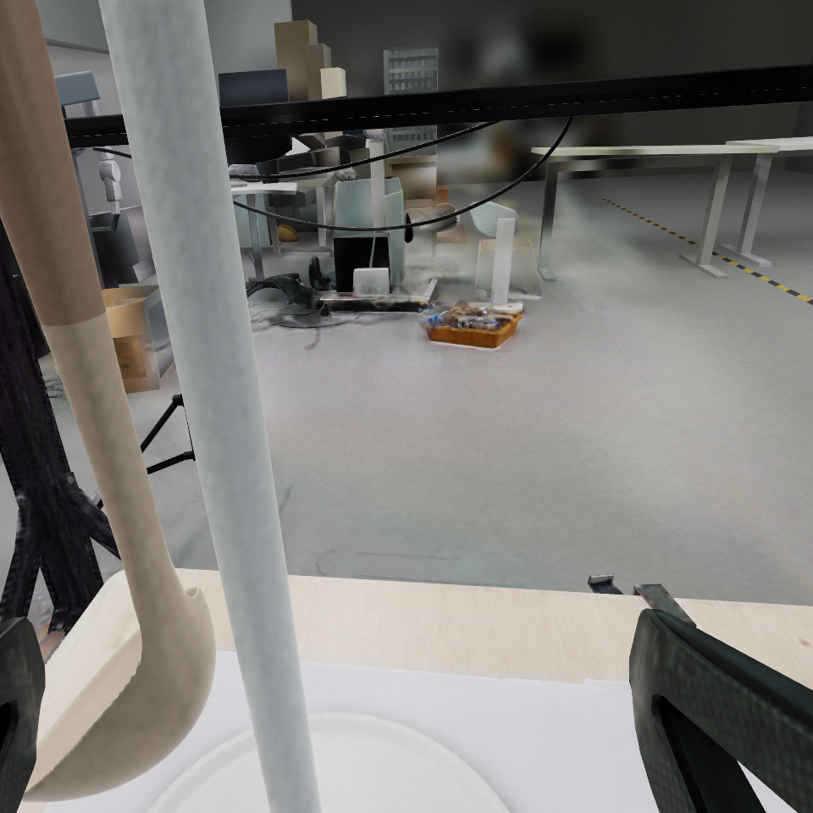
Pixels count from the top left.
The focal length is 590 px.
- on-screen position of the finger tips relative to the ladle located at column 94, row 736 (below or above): above
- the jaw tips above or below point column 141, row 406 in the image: below
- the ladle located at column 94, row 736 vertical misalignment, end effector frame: 3.4 inches down
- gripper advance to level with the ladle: 2.1 inches
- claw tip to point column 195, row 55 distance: 4.3 inches
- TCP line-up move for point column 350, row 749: 0.3 inches right and 9.3 inches down
